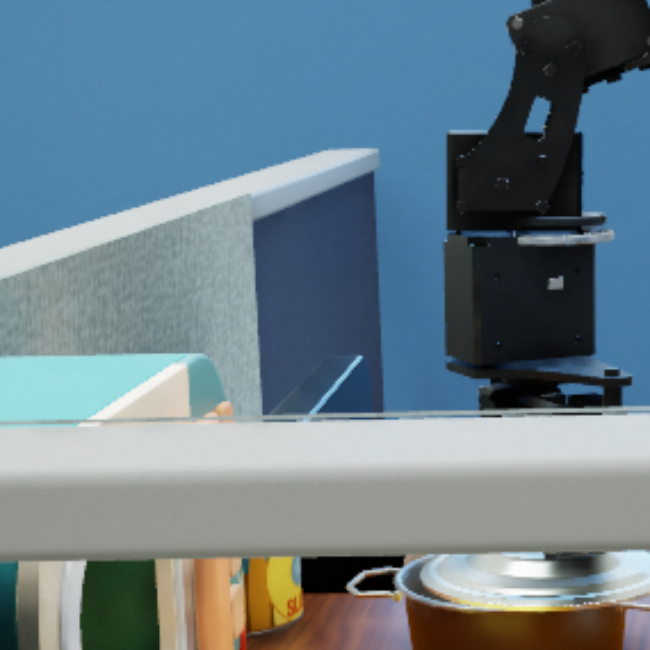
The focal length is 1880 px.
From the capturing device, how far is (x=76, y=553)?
40.9 cm

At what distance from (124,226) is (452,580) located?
44.2 centimetres

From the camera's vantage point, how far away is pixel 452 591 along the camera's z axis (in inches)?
25.23

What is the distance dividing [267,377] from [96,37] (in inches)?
27.21

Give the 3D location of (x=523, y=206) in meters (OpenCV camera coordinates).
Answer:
(0.067, -0.040, 0.630)

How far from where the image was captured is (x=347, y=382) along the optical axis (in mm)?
1042

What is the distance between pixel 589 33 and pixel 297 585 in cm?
31.1

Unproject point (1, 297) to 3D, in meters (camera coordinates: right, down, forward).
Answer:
(-0.134, -0.011, 0.790)

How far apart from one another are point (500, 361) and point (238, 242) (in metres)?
0.605

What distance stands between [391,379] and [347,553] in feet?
4.978

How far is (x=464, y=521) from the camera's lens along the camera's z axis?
1.300ft

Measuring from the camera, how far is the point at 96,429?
45.3 centimetres

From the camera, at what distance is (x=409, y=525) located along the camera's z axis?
15.67 inches

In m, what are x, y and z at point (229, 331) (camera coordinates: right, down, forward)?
(-0.060, 0.004, 1.194)

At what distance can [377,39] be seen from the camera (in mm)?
1870

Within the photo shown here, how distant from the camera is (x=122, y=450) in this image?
426 mm

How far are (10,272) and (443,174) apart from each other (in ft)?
3.612

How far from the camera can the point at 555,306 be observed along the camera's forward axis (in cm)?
63.9
